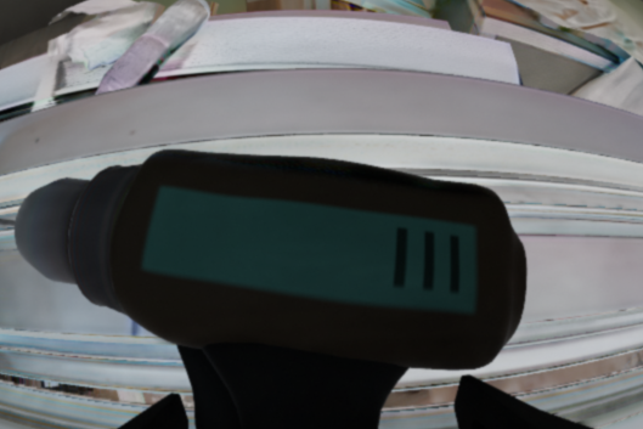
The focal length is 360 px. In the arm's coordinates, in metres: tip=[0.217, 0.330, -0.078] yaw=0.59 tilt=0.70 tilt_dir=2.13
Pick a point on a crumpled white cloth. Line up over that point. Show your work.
Crumpled white cloth: at (125, 22)
Spot straight below the gripper: (319, 402)
Gap right in the picture: about -0.185 m
Gap up in the picture: about 0.335 m
Picture right, in the arm's axes = (cos(yaw), sin(yaw)) = (cos(0.59), sin(0.59)) = (0.831, 0.556)
Picture up, in the arm's axes = (-sin(yaw), cos(yaw)) = (-0.556, 0.831)
Move = gap right * picture right + gap up * picture up = -0.185 * (0.831, 0.556) + 0.335 * (-0.556, 0.831) = (-0.340, 0.176) m
New position = tip + move = (0.217, 0.330) + (-0.340, 0.176) = (-0.123, 0.506) m
Distance to move = sqrt((-0.340)^2 + 0.176^2) = 0.383 m
Already lined up (within 0.02 m)? 0.383 >= 0.02, so no
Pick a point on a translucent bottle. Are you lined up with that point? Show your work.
Translucent bottle: at (181, 16)
Spot straight below the gripper: (319, 402)
Gap right in the picture: about -0.116 m
Gap up in the picture: about 0.314 m
Picture right, in the arm's axes = (cos(yaw), sin(yaw)) = (cos(0.59), sin(0.59)) = (0.831, 0.556)
Picture up, in the arm's axes = (-sin(yaw), cos(yaw)) = (-0.556, 0.831)
Move = gap right * picture right + gap up * picture up = -0.116 * (0.831, 0.556) + 0.314 * (-0.556, 0.831) = (-0.271, 0.196) m
New position = tip + move = (0.217, 0.330) + (-0.271, 0.196) = (-0.054, 0.526) m
Distance to move = sqrt((-0.271)^2 + 0.196^2) = 0.334 m
Lined up (within 0.02 m)? 0.334 >= 0.02, so no
